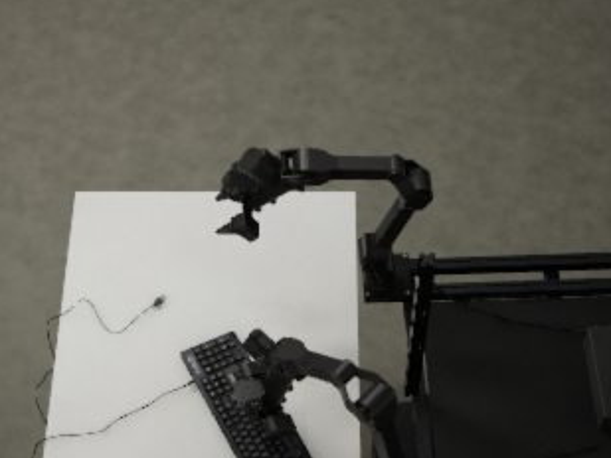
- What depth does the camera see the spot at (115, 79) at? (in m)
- Around 4.69 meters.
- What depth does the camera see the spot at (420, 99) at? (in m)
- Around 4.63 meters.
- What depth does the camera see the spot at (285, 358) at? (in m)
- Around 2.84 meters.
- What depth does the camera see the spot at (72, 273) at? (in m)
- Around 3.33 meters.
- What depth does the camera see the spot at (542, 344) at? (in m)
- Around 3.24 meters.
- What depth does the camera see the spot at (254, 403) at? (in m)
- Around 2.92 meters.
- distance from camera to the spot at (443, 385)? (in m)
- That's 3.17 meters.
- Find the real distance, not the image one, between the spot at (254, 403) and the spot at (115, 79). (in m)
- It's about 2.04 meters.
